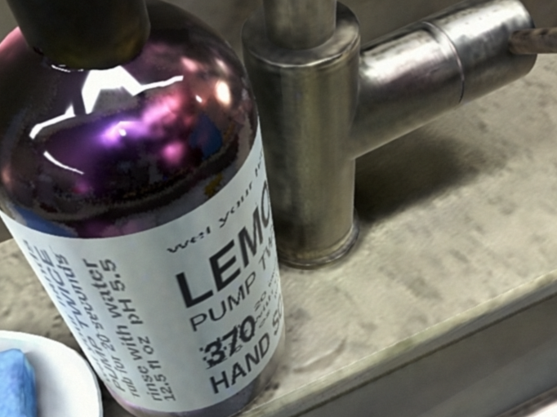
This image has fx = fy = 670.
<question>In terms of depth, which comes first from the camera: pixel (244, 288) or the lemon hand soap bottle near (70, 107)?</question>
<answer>The lemon hand soap bottle near (70, 107).</answer>
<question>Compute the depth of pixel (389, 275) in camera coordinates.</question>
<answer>281 mm.</answer>
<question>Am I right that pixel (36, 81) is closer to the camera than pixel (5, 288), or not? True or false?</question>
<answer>True.</answer>
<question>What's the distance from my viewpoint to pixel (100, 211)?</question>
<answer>147 mm.</answer>
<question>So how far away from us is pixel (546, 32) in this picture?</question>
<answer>236 mm.</answer>
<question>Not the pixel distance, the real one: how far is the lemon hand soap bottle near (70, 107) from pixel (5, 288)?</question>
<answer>173 mm.</answer>
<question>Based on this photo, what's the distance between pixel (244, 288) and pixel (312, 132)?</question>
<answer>61 mm.</answer>
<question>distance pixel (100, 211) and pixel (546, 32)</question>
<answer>172 mm.</answer>
